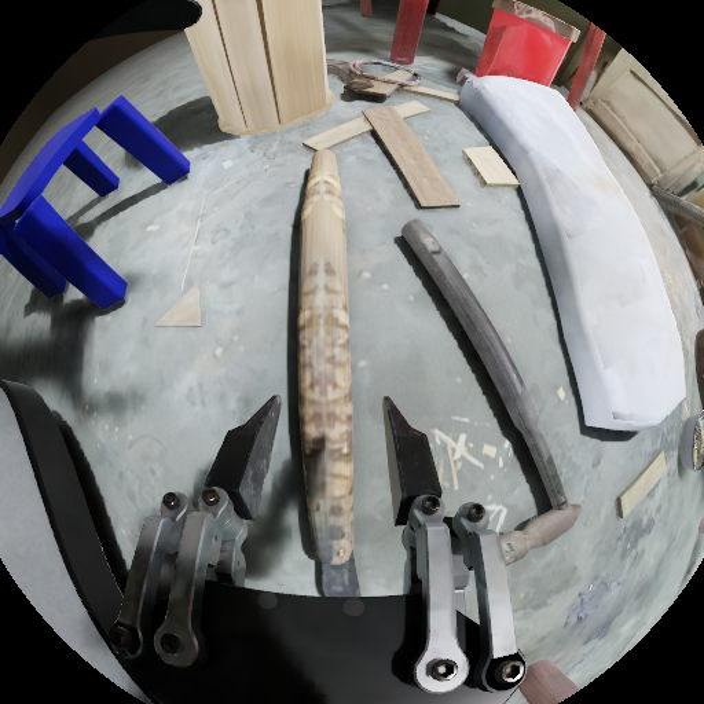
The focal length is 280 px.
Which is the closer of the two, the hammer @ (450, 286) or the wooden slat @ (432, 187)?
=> The hammer.
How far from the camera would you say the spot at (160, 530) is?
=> 50 mm.
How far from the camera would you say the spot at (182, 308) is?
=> 237 mm.
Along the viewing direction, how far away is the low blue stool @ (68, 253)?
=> 153 mm.
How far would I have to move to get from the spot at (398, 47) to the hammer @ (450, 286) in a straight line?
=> 585 mm.
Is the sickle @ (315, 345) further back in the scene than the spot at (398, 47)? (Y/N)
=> N.
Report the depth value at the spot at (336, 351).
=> 199 mm.
